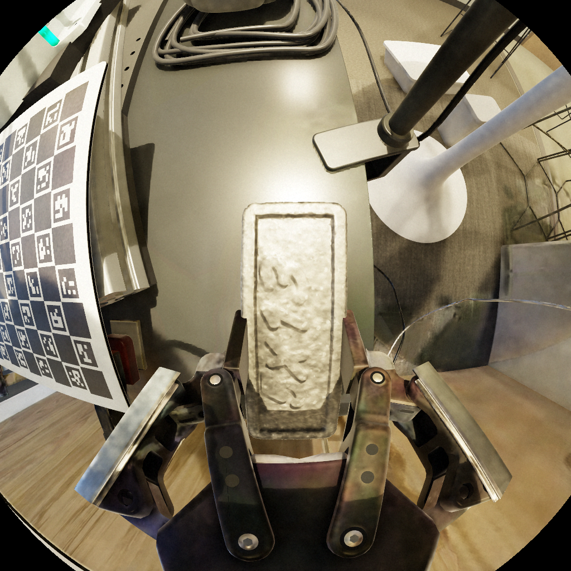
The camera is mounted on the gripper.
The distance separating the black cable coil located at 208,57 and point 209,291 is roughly 18.7 cm.
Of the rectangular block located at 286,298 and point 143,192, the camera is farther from point 143,192.
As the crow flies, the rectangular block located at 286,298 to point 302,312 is 1.0 cm.
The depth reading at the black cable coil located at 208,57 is 12.7 cm.
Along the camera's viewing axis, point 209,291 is 15.0 cm out.
